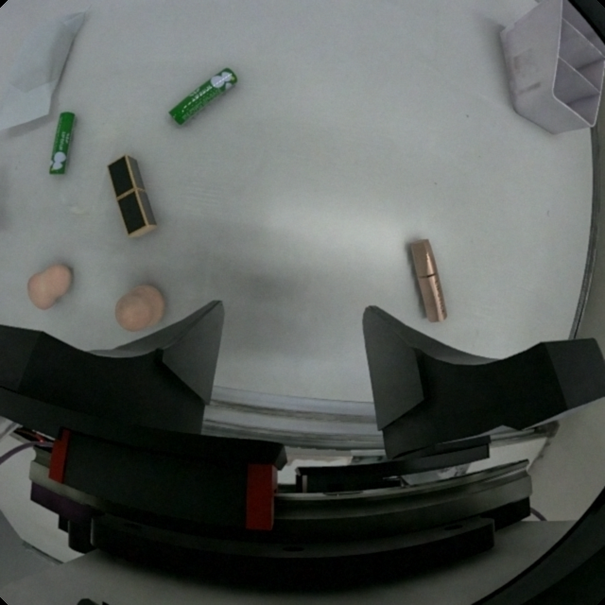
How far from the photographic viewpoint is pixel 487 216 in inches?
10.41

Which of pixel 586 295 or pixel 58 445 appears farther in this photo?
pixel 586 295

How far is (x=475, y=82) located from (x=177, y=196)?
35.3 cm

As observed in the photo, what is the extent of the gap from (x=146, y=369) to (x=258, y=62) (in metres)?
0.287

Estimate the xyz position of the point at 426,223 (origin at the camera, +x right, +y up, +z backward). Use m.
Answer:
(0.122, 0.078, -0.262)

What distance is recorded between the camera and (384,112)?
234mm

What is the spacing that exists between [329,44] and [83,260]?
0.335 m

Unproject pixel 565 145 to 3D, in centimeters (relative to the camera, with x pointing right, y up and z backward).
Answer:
(37.6, 22.5, -24.9)

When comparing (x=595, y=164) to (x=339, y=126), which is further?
(x=595, y=164)

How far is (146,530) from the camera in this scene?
2.4 centimetres

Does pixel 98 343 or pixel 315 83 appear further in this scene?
pixel 98 343

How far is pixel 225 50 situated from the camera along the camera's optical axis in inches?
8.08

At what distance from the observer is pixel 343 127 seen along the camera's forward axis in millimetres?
235

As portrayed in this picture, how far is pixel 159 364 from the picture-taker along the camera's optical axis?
0.079 m

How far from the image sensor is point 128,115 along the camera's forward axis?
212 mm

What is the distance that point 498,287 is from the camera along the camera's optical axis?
0.284 m

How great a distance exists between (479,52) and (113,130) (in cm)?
43.2

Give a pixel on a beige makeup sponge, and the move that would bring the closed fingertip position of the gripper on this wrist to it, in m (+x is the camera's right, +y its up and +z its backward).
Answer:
(147, 302), offset (-0.126, -0.002, -0.079)

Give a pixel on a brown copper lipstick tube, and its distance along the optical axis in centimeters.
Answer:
[424, 267], 25.2 centimeters
